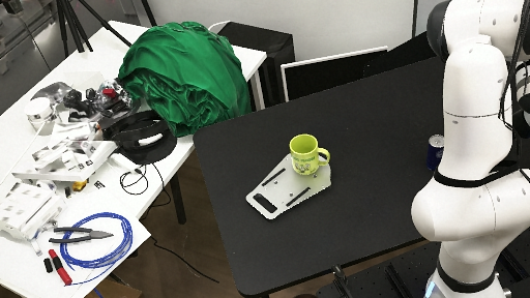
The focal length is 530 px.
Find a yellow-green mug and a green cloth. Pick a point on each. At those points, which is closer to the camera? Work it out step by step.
Yellow-green mug: at (306, 144), depth ≈ 164.6 cm
Green cloth: at (178, 57), depth ≈ 191.0 cm
Depths: 164.6 < 191.0
Closer: yellow-green mug
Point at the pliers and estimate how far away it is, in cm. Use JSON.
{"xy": [89, 237], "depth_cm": 161.3}
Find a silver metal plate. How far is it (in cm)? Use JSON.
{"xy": [287, 191], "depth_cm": 159.9}
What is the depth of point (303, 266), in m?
1.44
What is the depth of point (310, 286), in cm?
216.6
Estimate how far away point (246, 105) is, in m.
2.14
